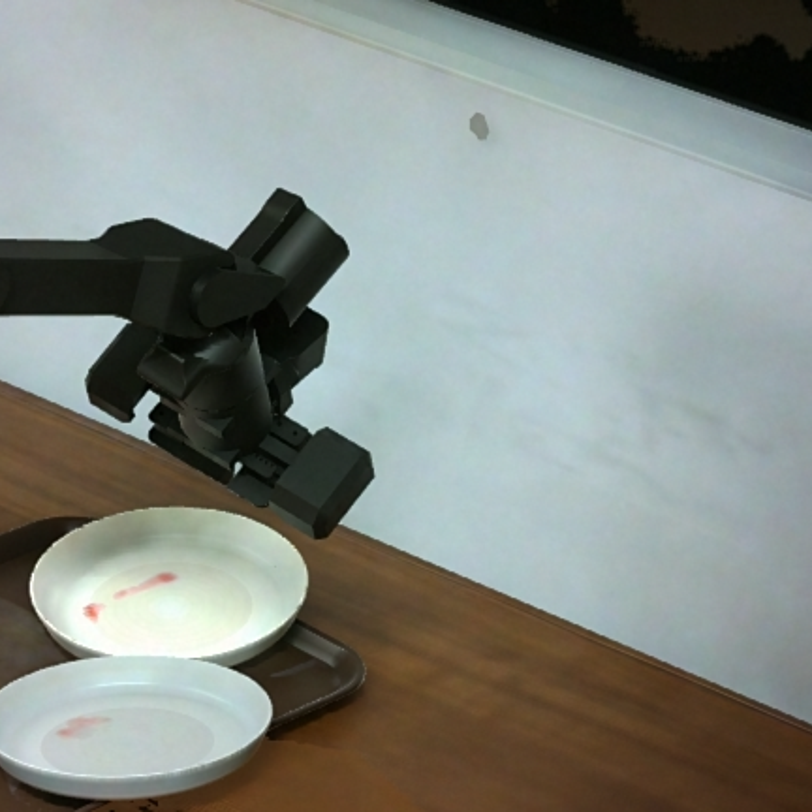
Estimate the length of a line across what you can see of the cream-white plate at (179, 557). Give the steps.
Real size ≈ 18.4 cm
Edges: (32, 577), (306, 592)
Apparent size = √((306 − 32)² + (592 − 577)²) = 274 px
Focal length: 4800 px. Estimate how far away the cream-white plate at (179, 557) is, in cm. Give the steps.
Depth = focal length × real size ÷ apparent size = 4800 × 18.4 ÷ 274 = 322.3 cm
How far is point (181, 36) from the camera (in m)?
3.30
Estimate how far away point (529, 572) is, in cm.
325.6
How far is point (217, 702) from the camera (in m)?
3.09
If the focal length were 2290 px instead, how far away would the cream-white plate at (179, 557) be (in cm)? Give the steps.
Depth = focal length × real size ÷ apparent size = 2290 × 18.4 ÷ 274 = 153.8 cm
